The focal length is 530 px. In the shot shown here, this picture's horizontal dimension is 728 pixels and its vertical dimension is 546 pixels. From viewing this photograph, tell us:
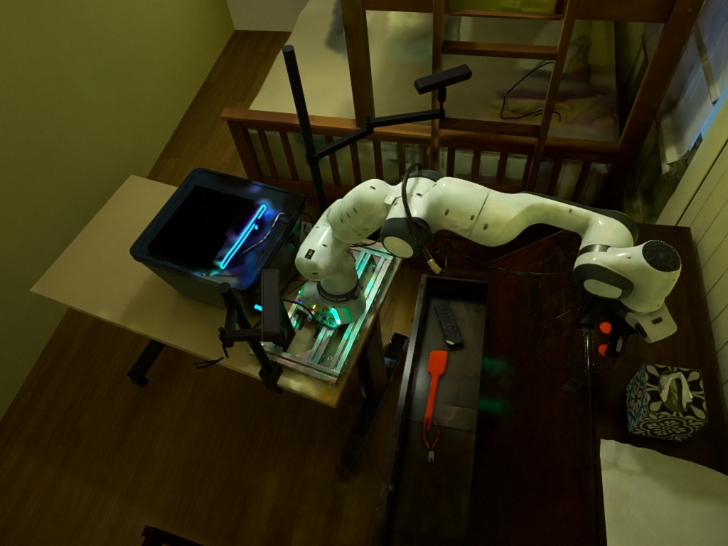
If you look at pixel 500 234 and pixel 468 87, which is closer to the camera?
pixel 500 234

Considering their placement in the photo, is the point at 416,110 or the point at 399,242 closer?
the point at 399,242

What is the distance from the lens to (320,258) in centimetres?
134.7

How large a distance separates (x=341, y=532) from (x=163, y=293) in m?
1.14

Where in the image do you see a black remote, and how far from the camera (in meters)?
(450, 320), 1.770 meters

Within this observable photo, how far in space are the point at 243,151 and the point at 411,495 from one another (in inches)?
61.28

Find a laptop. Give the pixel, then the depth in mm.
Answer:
[226,222], 1645 mm

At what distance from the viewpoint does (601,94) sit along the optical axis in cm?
220.6

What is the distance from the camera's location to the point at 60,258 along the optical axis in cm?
197.0

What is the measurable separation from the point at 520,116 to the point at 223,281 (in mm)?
1329

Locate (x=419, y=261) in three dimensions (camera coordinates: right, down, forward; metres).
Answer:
(0.292, -0.061, 2.792)

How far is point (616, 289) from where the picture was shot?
3.326 feet

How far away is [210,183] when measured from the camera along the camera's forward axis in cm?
178.5

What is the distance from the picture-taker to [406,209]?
3.562 feet

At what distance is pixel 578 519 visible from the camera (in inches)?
43.53

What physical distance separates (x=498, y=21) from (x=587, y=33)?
408 mm

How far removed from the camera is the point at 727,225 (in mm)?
1307

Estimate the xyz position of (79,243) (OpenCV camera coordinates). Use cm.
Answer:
(-106.8, -11.1, 200.4)

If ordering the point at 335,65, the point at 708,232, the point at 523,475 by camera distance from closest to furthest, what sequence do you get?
the point at 523,475 → the point at 708,232 → the point at 335,65
